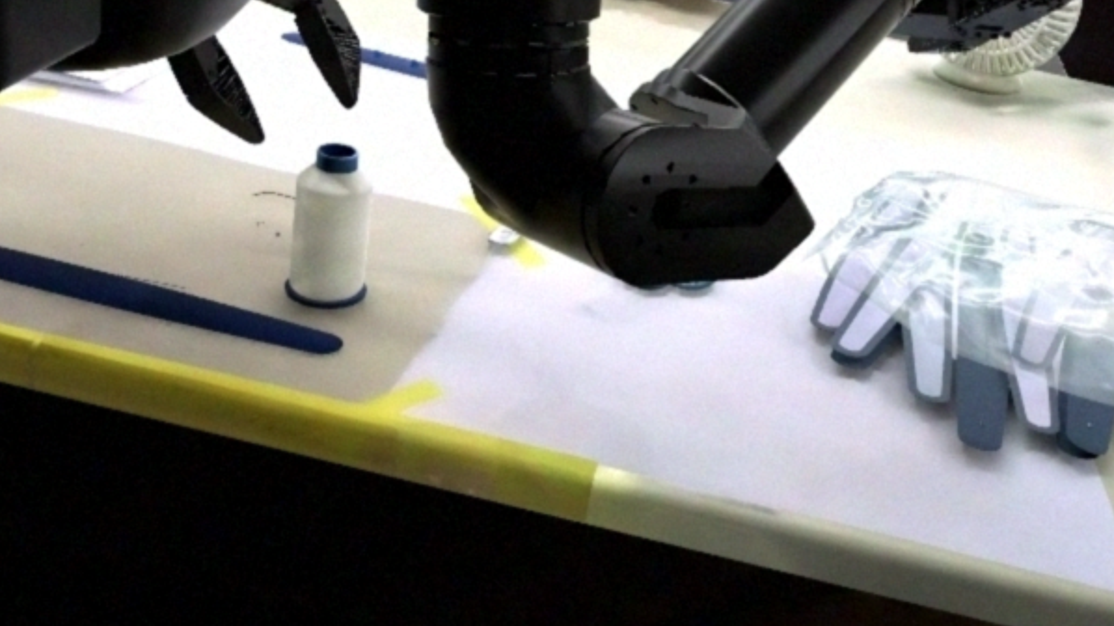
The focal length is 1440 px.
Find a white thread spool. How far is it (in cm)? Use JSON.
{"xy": [339, 274], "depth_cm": 102.6}
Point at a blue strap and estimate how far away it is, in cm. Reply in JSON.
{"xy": [172, 308], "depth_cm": 98.9}
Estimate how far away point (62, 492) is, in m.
1.622
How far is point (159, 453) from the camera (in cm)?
172.0
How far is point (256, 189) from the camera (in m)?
1.191
